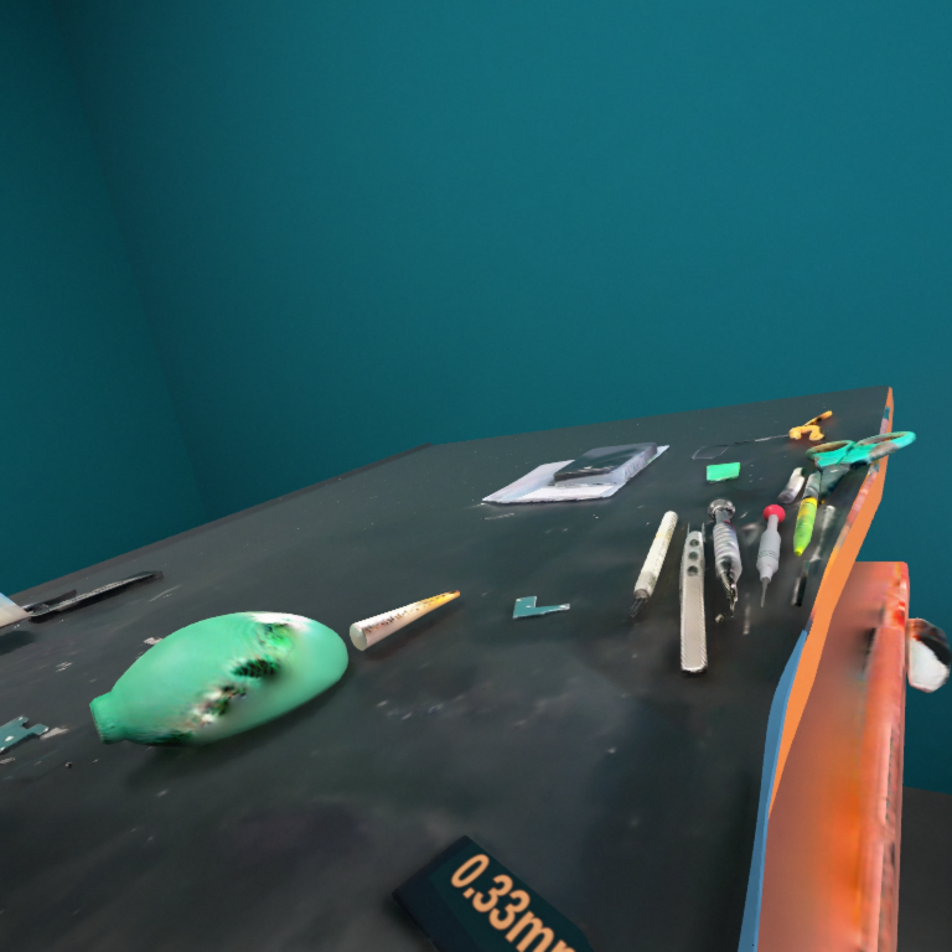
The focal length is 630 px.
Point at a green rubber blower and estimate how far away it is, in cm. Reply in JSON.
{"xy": [181, 697], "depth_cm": 24.3}
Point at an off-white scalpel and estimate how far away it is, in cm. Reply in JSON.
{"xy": [647, 584], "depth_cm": 30.5}
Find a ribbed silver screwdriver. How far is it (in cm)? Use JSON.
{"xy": [727, 549], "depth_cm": 31.8}
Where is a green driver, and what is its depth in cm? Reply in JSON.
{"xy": [806, 524], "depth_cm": 33.6}
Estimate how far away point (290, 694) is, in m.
0.27
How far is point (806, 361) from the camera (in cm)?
104.3
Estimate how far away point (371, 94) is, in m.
1.37
